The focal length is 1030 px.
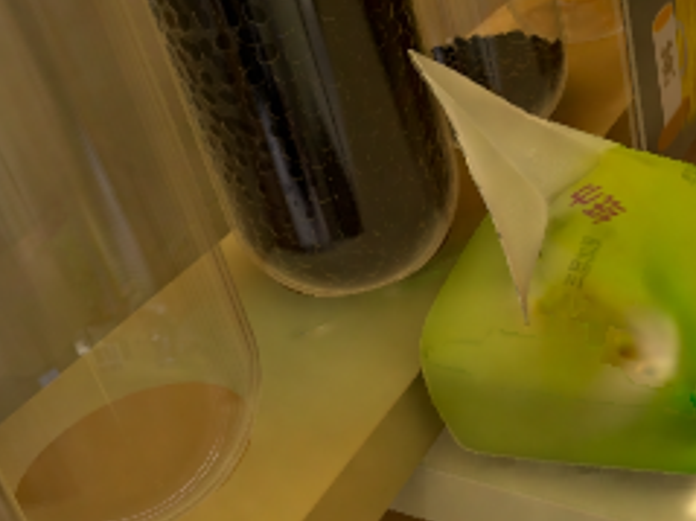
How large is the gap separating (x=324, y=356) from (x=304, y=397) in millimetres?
23

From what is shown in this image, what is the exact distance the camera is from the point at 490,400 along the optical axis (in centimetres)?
34.3

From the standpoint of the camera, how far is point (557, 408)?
33.1 cm

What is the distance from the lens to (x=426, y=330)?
1.161 ft

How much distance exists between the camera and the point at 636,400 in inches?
12.30

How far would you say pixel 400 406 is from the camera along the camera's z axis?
0.371m

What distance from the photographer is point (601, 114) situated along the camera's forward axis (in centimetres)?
51.7

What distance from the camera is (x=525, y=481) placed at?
0.362 meters

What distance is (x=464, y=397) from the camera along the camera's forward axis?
34.9 cm

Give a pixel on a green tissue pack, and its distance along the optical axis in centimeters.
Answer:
(580, 257), 33.3 centimeters

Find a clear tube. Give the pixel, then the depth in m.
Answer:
(359, 179), 0.398 m

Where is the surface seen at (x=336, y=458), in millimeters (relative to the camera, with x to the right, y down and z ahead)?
(-2, 65, 353)

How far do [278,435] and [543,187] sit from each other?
12.5 centimetres

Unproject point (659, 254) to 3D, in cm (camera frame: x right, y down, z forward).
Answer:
(10.4, -0.1, 33.3)
